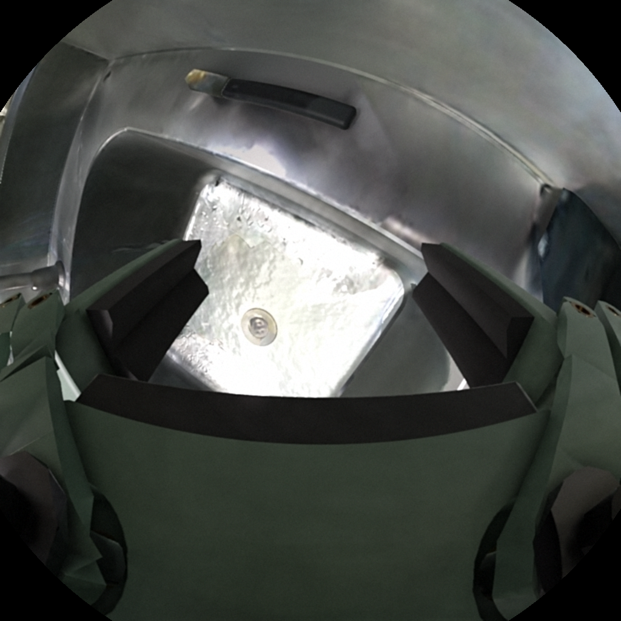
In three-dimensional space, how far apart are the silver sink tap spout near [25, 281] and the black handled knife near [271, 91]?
434mm
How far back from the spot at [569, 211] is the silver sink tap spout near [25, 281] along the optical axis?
107mm
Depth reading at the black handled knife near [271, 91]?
142mm
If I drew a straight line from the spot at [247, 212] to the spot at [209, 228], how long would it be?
94mm
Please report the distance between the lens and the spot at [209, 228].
480mm
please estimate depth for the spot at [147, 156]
282mm
